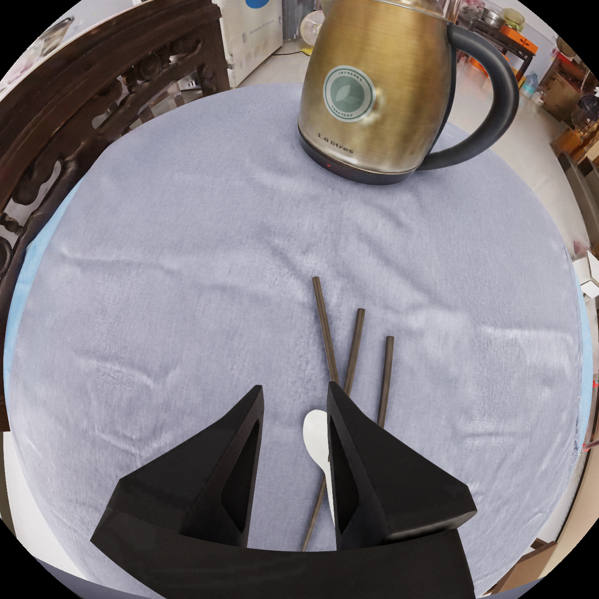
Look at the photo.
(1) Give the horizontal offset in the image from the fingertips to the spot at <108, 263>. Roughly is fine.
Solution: 8 inches to the left, more or less.
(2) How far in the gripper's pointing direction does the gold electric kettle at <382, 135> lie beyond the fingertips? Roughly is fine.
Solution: 6 inches along the approach axis.
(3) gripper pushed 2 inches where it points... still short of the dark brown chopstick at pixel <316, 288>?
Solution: yes
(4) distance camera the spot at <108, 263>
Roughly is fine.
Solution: Maybe 9 inches.
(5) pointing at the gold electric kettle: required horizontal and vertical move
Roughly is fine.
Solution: Move 3 inches to the right and 6 inches up.
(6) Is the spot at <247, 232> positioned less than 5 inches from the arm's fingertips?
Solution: no
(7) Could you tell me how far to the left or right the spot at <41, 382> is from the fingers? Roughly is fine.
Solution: Should be 12 inches to the left.
